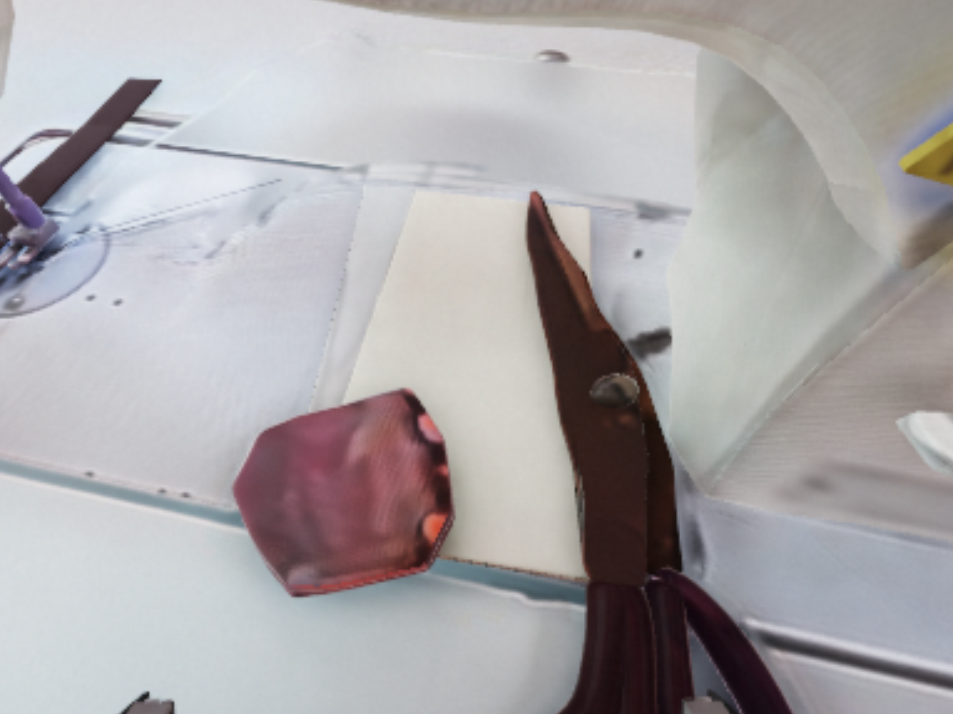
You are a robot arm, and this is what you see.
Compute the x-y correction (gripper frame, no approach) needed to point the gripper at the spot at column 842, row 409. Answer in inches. Move the gripper 3.7 in right and 2.0 in up.
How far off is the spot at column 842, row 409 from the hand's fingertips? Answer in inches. About 4.3 in straight-line.
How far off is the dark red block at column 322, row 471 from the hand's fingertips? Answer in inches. About 2.9 in straight-line.
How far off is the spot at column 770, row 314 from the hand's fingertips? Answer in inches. About 4.2 in straight-line.
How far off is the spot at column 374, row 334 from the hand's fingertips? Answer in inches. About 4.9 in straight-line.
